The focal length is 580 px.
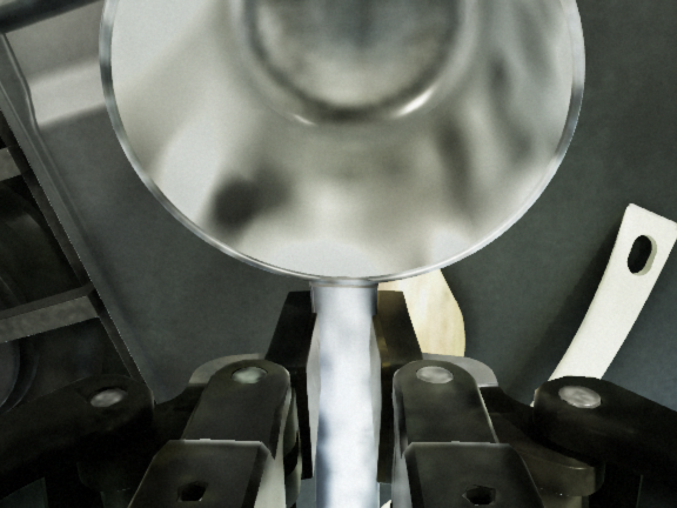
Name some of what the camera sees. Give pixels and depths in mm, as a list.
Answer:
- white spoon (588, 351): 211 mm

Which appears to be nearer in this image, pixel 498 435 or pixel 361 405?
pixel 498 435

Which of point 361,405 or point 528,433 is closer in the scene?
point 528,433

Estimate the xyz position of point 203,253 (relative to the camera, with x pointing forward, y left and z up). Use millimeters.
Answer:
(222, 51, 0)

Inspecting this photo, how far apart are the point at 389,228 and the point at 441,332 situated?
0.122 m

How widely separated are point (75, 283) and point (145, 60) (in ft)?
0.722

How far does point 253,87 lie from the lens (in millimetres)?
118

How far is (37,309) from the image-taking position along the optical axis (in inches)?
9.02

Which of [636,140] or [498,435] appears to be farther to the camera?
[636,140]

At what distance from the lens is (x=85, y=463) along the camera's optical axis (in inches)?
2.91

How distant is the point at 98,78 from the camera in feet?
0.655

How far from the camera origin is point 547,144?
0.086 m

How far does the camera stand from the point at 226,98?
11.2 cm

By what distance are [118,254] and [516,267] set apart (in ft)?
0.498

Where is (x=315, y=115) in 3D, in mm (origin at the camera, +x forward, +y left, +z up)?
(124, 5, 29)

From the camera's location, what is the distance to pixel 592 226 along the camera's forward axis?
0.212 metres

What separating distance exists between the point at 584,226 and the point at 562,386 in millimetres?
149

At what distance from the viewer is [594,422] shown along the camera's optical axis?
0.230 feet
